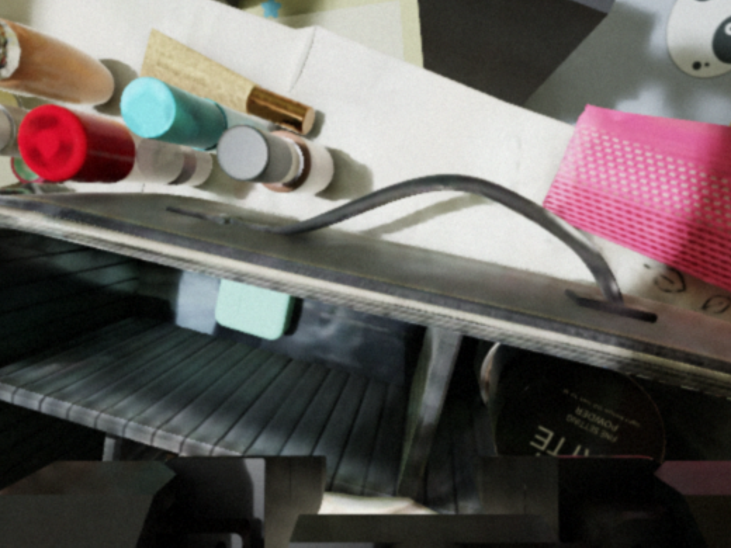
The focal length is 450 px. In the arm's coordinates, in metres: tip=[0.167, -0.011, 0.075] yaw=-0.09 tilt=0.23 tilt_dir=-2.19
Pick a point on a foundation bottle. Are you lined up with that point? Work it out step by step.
Foundation bottle: pixel (69, 68)
Going straight down, the gripper lands at: (415, 343)
Error right in the image ≈ -0.224 m
Error up in the image ≈ 0.190 m
Image right, in the arm's axes = (cos(yaw), sin(yaw)) = (cos(-0.09), sin(-0.09)) = (0.996, -0.090)
Image up, in the arm's axes = (-sin(yaw), cos(yaw)) = (0.090, 0.996)
Move = error right × image right + error up × image up = -0.224 × (0.996, -0.090) + 0.190 × (0.090, 0.996) = (-0.206, 0.209) m
Target = tip + move = (0.167, -0.011) + (-0.206, 0.209) = (-0.039, 0.198) m
Distance to move = √((-0.206)² + 0.209²) = 0.293 m
Lined up (within 0.02 m)? 0.293 ≥ 0.02, so no
